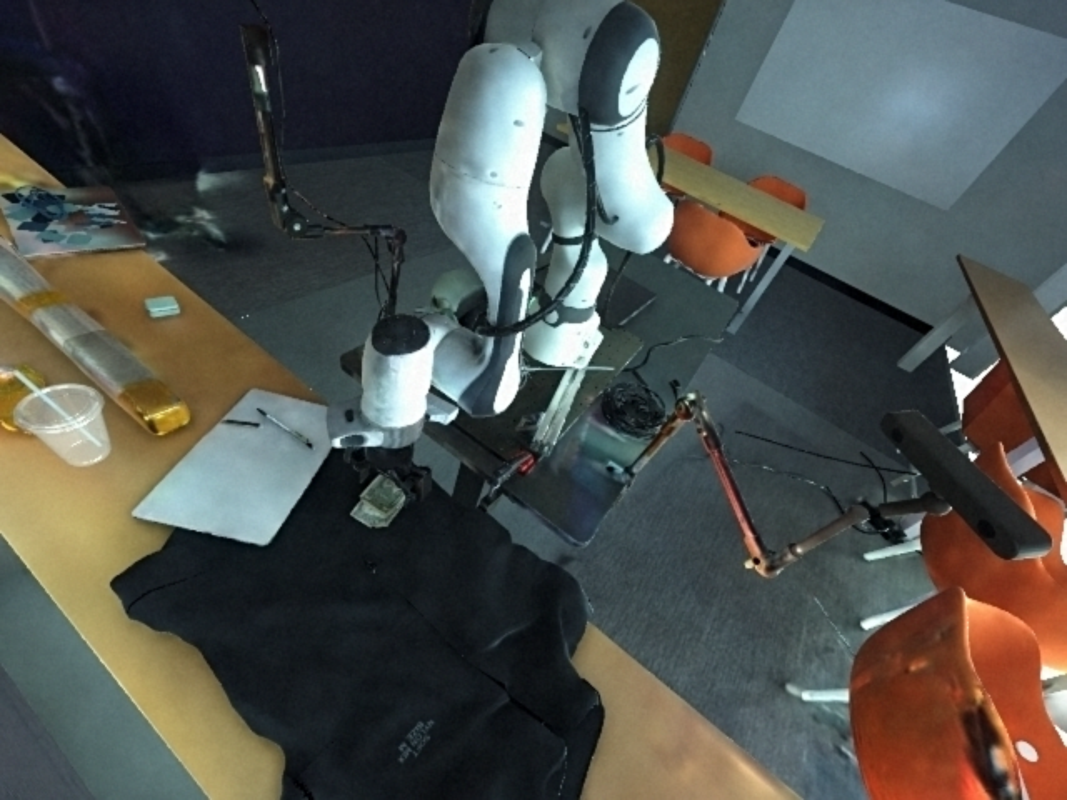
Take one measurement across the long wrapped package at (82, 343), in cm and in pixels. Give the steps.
Physical span ≈ 8.1 cm
Edges: (70, 358), (100, 325)
Apparent span = √((100 - 70)² + (358 - 325)²) = 45 px
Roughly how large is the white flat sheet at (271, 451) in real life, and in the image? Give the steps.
Physical span ≈ 29.9 cm
Edges: (196, 531), (318, 403)
Apparent span = √((318 - 196)² + (531 - 403)²) = 177 px
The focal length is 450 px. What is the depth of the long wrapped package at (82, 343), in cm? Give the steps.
Distance from the camera = focal length · physical span / apparent span = 450 · 8.1 / 45 = 81.0 cm
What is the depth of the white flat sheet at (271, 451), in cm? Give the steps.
Distance from the camera = focal length · physical span / apparent span = 450 · 29.9 / 177 = 76.0 cm
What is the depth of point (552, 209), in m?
0.818
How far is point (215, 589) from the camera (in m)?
0.620
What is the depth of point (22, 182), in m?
1.158
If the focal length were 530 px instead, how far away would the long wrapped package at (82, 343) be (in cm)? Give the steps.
Distance from the camera = focal length · physical span / apparent span = 530 · 8.1 / 45 = 95.4 cm
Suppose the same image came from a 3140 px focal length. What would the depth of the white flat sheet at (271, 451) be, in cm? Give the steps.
Distance from the camera = focal length · physical span / apparent span = 3140 · 29.9 / 177 = 530.4 cm
